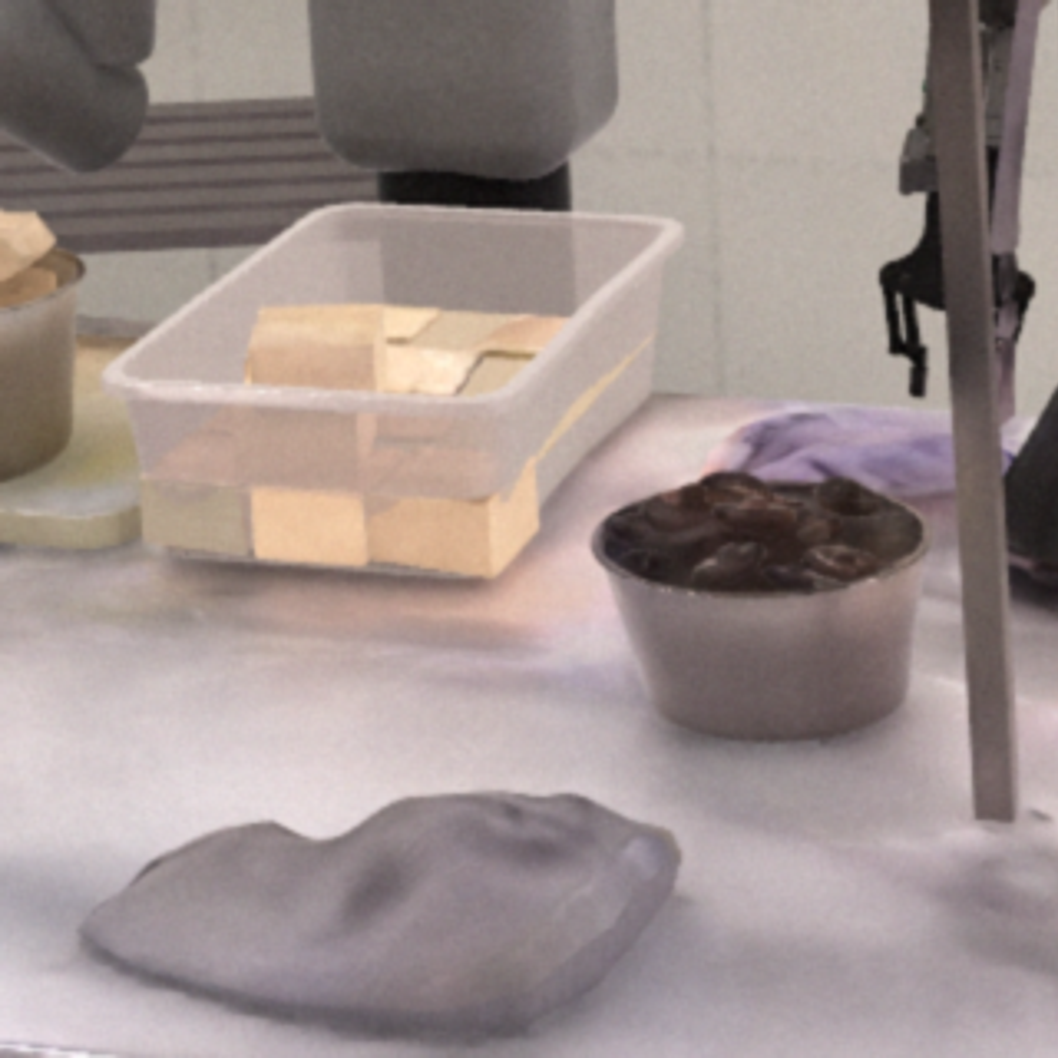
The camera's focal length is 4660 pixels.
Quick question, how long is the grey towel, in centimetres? Around 27 cm
